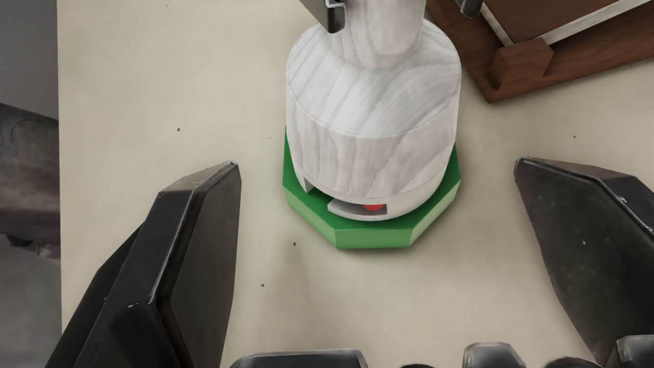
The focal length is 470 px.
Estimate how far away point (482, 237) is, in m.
0.121
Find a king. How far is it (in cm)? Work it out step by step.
Location: (346, 101)
Edge pixels: (286, 110), (457, 110)
Size in pixels = 457 - 286 = 171 px
Physical size ≈ 3.4 cm
Distance = focal length * physical size / size in pixels = 470 * 3.4 / 171 = 9.3 cm
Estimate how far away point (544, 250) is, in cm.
9.4
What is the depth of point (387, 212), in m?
0.109
